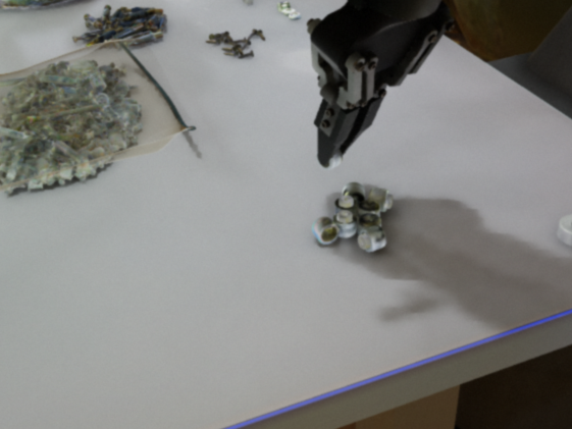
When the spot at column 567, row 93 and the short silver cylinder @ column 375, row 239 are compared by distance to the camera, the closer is the short silver cylinder @ column 375, row 239.
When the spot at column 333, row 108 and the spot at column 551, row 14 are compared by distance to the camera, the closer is the spot at column 333, row 108.
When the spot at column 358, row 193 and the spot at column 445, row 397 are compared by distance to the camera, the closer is the spot at column 358, row 193.
